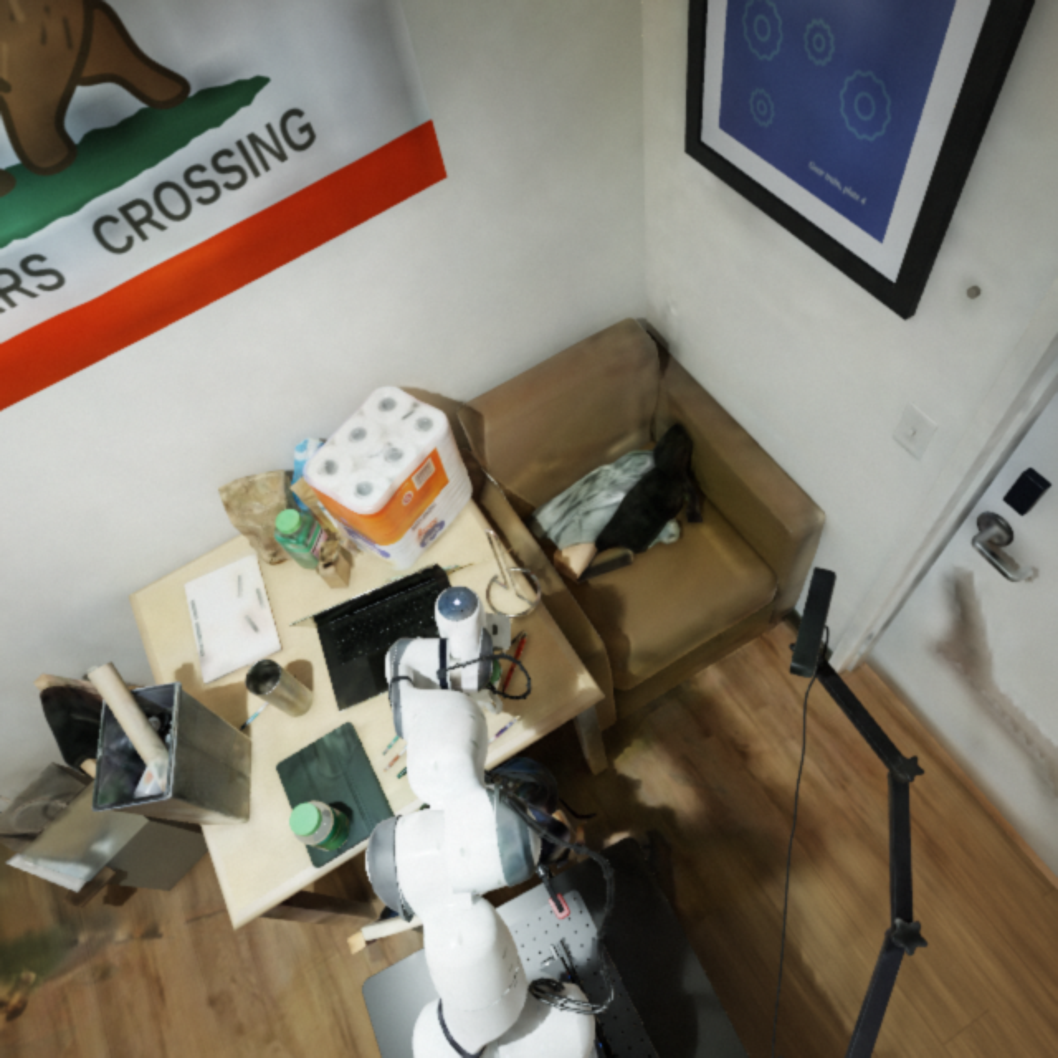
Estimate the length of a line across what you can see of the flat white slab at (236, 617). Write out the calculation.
Real size ≈ 20.1 cm
Endpoints: (193, 629), (271, 608)
Size in the image = √((271 - 193)² + (629 - 608)²) = 81 px
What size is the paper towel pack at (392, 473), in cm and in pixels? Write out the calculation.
Real size ≈ 36.6 cm
Endpoints: (340, 424), (447, 525)
Size in the image = √((447 - 340)² + (525 - 424)²) = 147 px
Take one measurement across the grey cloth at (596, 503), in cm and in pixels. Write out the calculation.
Real size ≈ 39.8 cm
Endpoints: (540, 541), (654, 465)
Size in the image = √((654 - 540)² + (541 - 465)²) = 137 px
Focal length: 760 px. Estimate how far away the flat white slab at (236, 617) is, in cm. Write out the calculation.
Depth = focal length × real size / size in the image = 760 × 20.1 / 81 = 188.6 cm
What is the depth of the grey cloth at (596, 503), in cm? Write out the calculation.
Depth = focal length × real size / size in the image = 760 × 39.8 / 137 = 220.8 cm
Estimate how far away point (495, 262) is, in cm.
181.0
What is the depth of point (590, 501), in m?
2.174
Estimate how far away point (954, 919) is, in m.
2.029
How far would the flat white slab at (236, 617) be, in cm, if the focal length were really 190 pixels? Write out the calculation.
Depth = focal length × real size / size in the image = 190 × 20.1 / 81 = 47.1 cm
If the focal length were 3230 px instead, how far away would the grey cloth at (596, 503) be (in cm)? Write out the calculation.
Depth = focal length × real size / size in the image = 3230 × 39.8 / 137 = 938.4 cm
